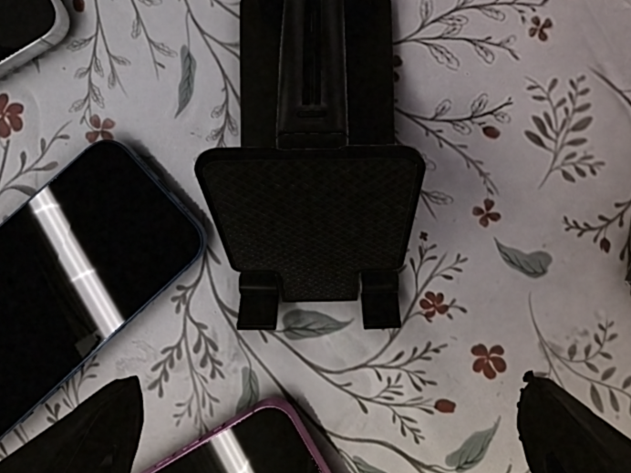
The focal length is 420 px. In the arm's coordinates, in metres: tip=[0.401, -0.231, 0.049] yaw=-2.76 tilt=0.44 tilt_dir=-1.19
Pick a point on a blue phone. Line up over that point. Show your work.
Blue phone: at (51, 258)
Where the gripper would land: (332, 300)
Error right in the image ≈ -0.125 m
Error up in the image ≈ 0.019 m
Image right, in the arm's axes = (cos(yaw), sin(yaw)) = (cos(-2.76), sin(-2.76)) = (-0.928, -0.372)
Image up, in the arm's axes = (-sin(yaw), cos(yaw)) = (0.372, -0.928)
Move = error right * image right + error up * image up = -0.125 * (-0.928, -0.372) + 0.019 * (0.372, -0.928) = (0.123, 0.029) m
Goal = tip + move = (0.401, -0.231) + (0.123, 0.029) = (0.524, -0.202) m
Distance to move = sqrt(0.123^2 + 0.029^2) = 0.126 m
Lined up before the move (within 0.02 m)? 0.126 >= 0.02, so no
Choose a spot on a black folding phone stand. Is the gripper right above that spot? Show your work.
Black folding phone stand: at (306, 44)
Where the gripper would land: (332, 300)
Error right in the image ≈ -0.010 m
Error up in the image ≈ 0.107 m
Image right, in the arm's axes = (cos(yaw), sin(yaw)) = (cos(-2.76), sin(-2.76)) = (-0.928, -0.372)
Image up, in the arm's axes = (-sin(yaw), cos(yaw)) = (0.372, -0.928)
Move = error right * image right + error up * image up = -0.010 * (-0.928, -0.372) + 0.107 * (0.372, -0.928) = (0.049, -0.096) m
Goal = tip + move = (0.401, -0.231) + (0.049, -0.096) = (0.450, -0.327) m
Distance to move = sqrt(0.049^2 + (-0.096)^2) = 0.108 m
Lined up (within 0.02 m)? 0.108 >= 0.02, so no
